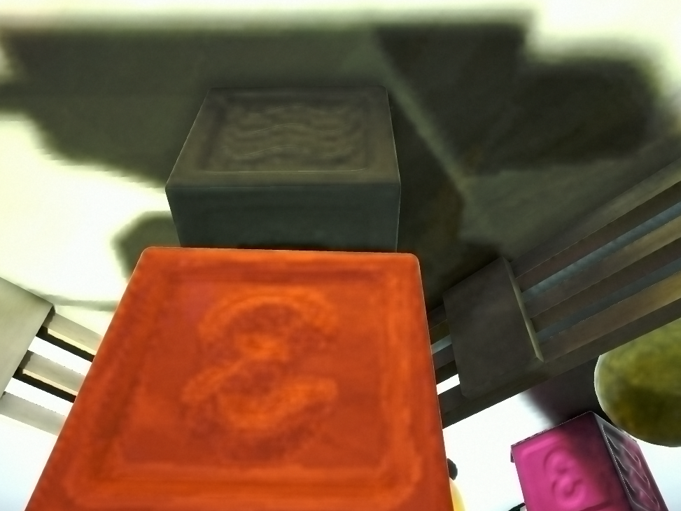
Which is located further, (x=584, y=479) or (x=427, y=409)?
(x=584, y=479)

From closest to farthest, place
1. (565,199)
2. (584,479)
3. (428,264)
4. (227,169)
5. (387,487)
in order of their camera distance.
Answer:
(387,487)
(227,169)
(565,199)
(428,264)
(584,479)

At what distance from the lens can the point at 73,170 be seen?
0.18 metres

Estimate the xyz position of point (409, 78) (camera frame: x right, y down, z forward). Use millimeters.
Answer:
(20, -52, 155)

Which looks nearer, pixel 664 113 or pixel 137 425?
pixel 137 425

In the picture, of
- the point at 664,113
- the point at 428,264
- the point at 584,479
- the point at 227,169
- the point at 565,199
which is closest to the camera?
the point at 227,169

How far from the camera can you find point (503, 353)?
0.17m

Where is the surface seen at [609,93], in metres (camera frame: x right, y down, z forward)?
(0.081, -0.049, 0.158)

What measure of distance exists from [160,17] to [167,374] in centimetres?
10.8

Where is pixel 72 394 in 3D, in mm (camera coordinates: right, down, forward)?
(-108, 56, 212)

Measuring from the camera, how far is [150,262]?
0.10 m

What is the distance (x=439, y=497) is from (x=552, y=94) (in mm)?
133

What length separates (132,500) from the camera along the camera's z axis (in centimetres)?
6.4

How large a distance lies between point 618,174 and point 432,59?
0.08 m

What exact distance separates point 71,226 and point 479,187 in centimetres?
14.7

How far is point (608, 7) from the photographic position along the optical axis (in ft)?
0.47

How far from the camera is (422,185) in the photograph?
18.0 centimetres

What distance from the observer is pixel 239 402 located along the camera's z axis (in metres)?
0.08

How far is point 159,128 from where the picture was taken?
0.546 ft

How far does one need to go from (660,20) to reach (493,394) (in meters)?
0.12

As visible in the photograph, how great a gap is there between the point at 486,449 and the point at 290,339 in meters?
0.26

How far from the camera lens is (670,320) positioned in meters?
0.15
